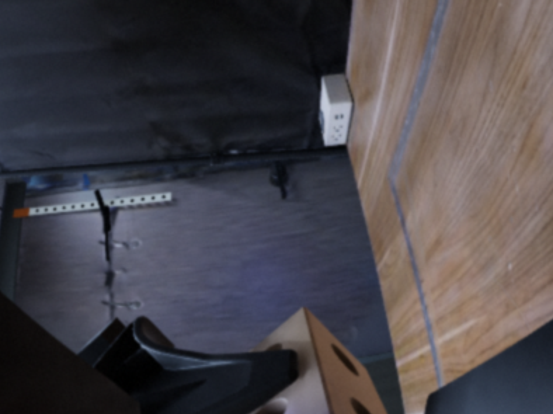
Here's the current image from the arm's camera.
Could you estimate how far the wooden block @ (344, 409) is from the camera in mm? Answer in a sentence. The camera is 81 millimeters from the wooden block @ (344, 409).
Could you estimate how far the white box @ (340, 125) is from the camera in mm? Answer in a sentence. The camera is 870 millimeters from the white box @ (340, 125).
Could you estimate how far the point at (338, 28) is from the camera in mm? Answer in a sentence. The camera is 780 millimeters from the point at (338, 28).
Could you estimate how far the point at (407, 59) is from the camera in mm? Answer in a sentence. The camera is 507 millimeters from the point at (407, 59).
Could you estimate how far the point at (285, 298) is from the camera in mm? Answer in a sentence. The camera is 2026 millimeters from the point at (285, 298).
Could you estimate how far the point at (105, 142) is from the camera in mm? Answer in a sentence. The camera is 1018 millimeters from the point at (105, 142).
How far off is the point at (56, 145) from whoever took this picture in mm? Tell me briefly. Estimated at 1001 millimeters.
